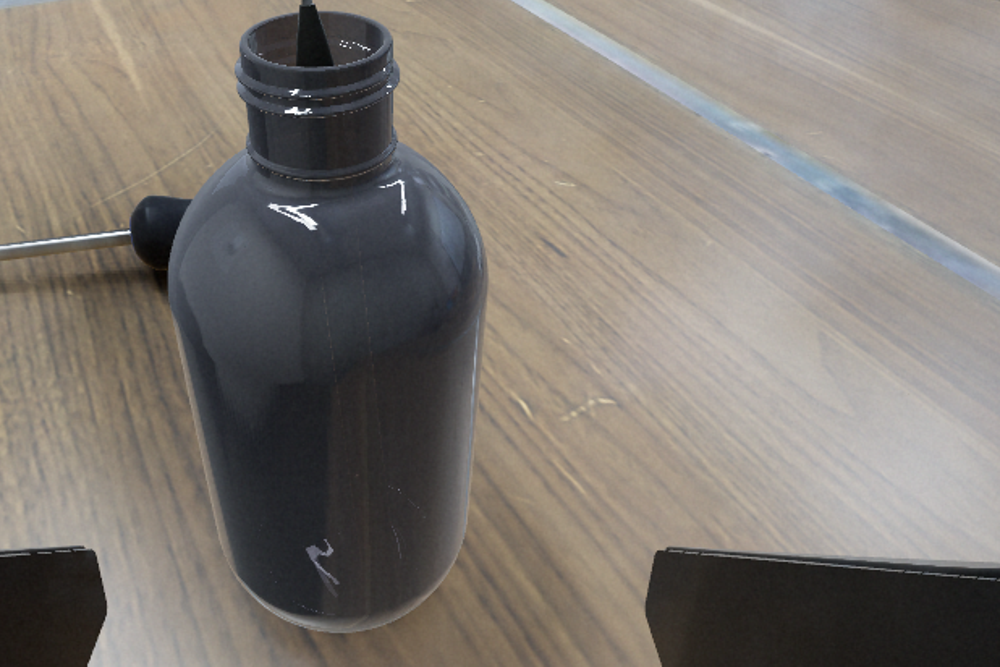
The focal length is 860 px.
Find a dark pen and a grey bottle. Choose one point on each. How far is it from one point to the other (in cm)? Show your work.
Dark pen: pixel (308, 25), depth ≈ 14.3 cm
Grey bottle: pixel (303, 439), depth ≈ 15.4 cm
Gap in the image plane ≈ 7.1 cm
Depth gap = 15.4 − 14.3 = 1.1 cm
Total distance = √(gap in the image plane² + depth gap²) = √(7.1² + 1.1²) = 7.2 cm
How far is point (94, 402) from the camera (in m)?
0.269
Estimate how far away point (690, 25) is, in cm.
50.6
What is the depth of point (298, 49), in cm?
14.5
